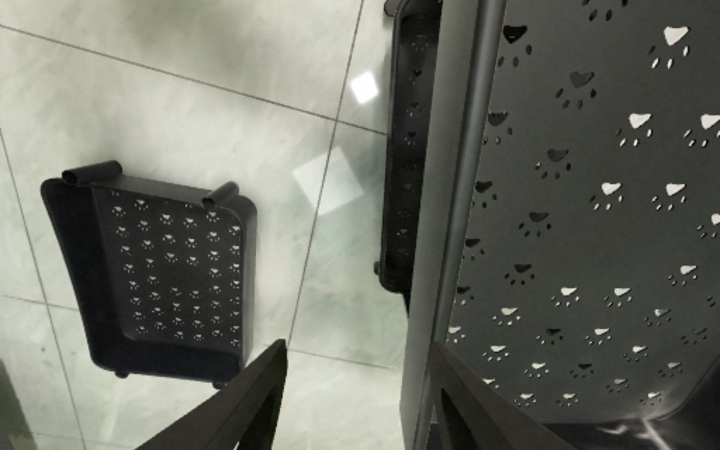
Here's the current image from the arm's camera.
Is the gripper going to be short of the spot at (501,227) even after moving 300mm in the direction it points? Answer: Nope.
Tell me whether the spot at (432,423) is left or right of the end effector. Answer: right
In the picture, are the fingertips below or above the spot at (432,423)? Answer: Above.
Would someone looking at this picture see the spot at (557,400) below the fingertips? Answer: Yep.
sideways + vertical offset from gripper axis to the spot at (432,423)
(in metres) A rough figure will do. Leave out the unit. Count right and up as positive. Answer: [0.08, -0.25]
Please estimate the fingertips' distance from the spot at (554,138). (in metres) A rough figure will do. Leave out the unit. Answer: 0.19
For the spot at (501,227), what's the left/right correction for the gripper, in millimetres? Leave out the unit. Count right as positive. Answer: 113
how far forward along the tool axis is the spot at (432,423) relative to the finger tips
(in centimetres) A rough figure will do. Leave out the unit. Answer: 14
